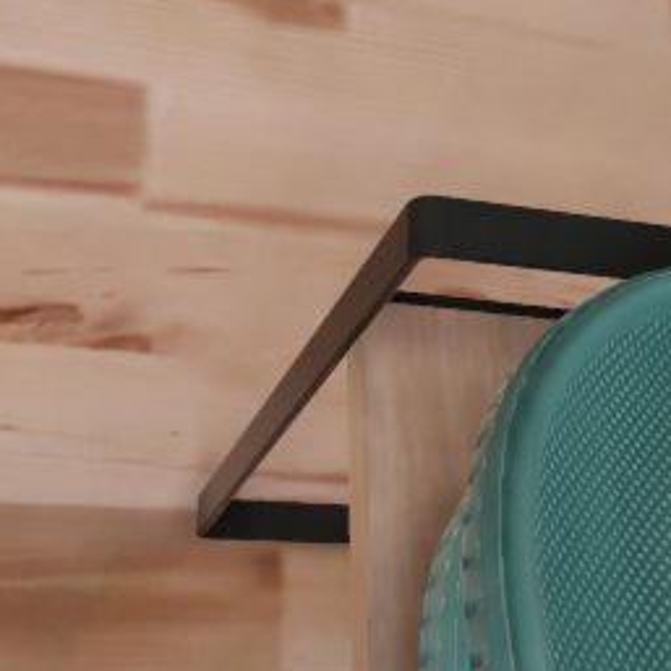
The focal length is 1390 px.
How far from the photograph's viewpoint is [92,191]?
0.41m

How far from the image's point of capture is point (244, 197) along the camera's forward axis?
0.42 m

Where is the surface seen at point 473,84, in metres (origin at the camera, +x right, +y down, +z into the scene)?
(0.047, -0.085, 0.465)

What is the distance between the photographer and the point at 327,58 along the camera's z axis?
0.45 metres

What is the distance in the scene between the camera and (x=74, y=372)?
390mm

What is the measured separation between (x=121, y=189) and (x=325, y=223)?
0.202 ft

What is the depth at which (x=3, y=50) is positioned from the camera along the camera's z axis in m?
0.42

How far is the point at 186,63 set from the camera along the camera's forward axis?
1.431ft

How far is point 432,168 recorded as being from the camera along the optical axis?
44.8 centimetres

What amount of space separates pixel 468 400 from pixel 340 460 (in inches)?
6.02

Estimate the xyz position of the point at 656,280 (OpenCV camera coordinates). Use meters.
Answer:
(0.046, -0.008, 0.198)

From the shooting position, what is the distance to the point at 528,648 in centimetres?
15.6

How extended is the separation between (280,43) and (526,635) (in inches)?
12.65

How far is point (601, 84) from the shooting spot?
1.581 ft

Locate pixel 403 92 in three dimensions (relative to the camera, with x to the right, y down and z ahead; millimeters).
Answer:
(22, -80, 456)
